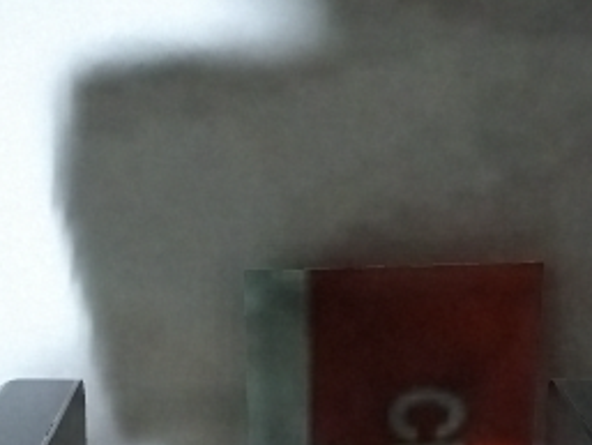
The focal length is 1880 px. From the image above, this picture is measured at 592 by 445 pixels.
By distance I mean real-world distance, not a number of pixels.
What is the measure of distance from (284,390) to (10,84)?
36 mm

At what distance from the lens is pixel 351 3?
5.91 inches

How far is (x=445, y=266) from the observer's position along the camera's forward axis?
6.22 inches

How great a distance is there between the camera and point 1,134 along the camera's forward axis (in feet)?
0.511

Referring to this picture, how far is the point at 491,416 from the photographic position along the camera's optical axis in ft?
0.540

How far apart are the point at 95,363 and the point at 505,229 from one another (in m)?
0.038

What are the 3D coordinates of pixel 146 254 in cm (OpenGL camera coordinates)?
(-1.3, -0.3, -16.1)

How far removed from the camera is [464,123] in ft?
0.507

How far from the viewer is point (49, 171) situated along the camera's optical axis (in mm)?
157

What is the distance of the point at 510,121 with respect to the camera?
0.507 feet

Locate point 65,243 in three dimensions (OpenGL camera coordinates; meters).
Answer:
(-0.020, -0.002, -0.160)

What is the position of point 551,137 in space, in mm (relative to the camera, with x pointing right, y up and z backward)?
(21, 7, -155)

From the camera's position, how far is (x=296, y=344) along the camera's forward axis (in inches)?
6.36

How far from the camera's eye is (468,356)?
0.530ft
